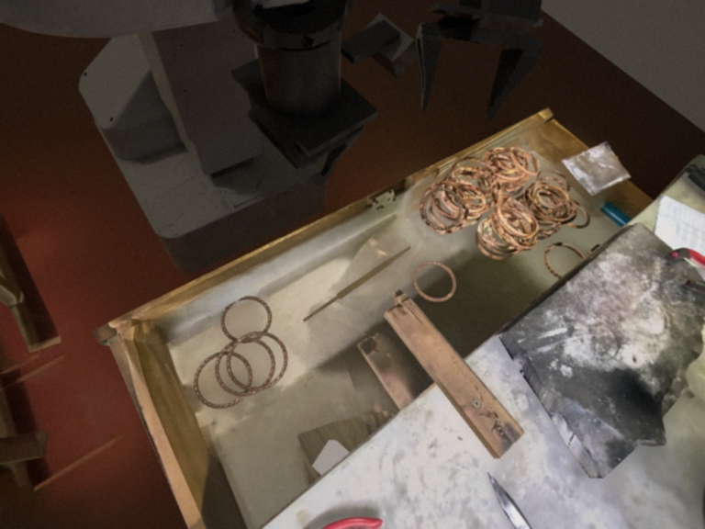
lens-to-soldering slab @ (639, 303) distance: 38.5 centimetres.
3D distance between the twisted ring @ (285, 351) and the olive-brown file @ (389, 261): 17.5 centimetres.
the clear plastic bag @ (597, 163) z-depth: 58.1 centimetres.
depth reading for the wooden bench block @ (420, 341): 34.6 centimetres.
